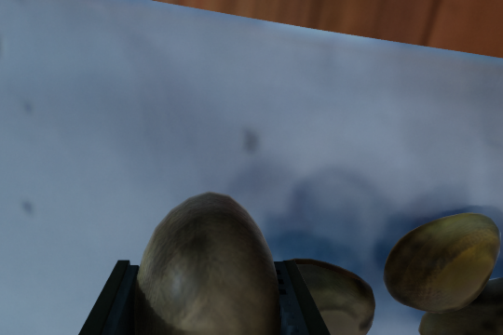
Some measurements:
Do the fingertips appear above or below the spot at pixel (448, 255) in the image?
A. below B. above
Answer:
A.
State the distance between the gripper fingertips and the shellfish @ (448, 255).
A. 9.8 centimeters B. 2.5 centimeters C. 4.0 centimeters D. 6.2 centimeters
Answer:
A.
